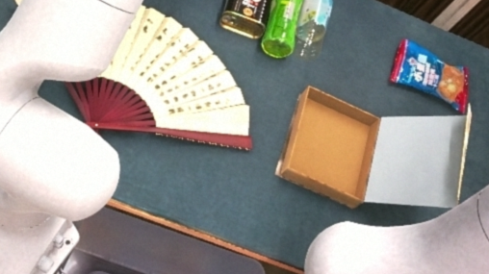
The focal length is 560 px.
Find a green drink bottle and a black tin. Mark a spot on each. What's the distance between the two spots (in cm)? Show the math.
Green drink bottle: at (289, 12), depth ≈ 119.0 cm
Black tin: at (241, 4), depth ≈ 117.8 cm
Offset across the image ≈ 10.4 cm
Depth offset = 119.0 - 117.8 = 1.2 cm
Straight-line distance = √(offset across the image² + depth offset²) = √(10.4² + 1.2²) = 10.5 cm
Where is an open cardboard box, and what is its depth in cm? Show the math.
Location: (322, 167)
Opposite edges: (284, 141), (463, 162)
Apparent size = √((463 - 284)² + (162 - 141)²) = 180 px
True size ≈ 33.1 cm
Distance from the camera = focal length × true size / apparent size = 560 × 33.1 / 180 = 103.0 cm
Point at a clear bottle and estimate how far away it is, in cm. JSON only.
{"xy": [310, 36], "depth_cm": 118.2}
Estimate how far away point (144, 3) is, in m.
1.183
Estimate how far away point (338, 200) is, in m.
1.100
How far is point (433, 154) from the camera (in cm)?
106.0
